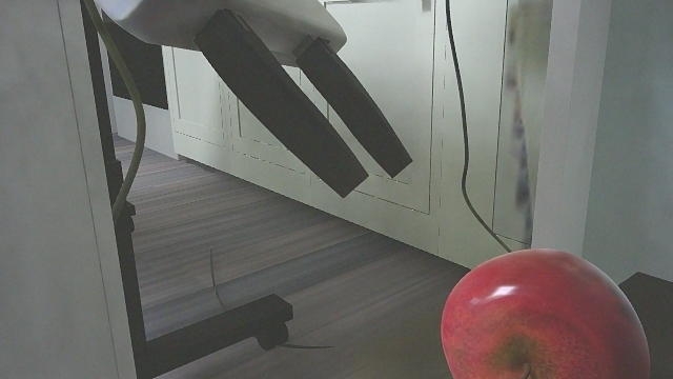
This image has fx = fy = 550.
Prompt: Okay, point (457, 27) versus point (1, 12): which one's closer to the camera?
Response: point (1, 12)

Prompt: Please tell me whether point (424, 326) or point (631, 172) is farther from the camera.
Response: point (424, 326)

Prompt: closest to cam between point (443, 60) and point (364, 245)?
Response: point (443, 60)

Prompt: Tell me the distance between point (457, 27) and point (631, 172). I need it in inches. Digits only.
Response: 31.3

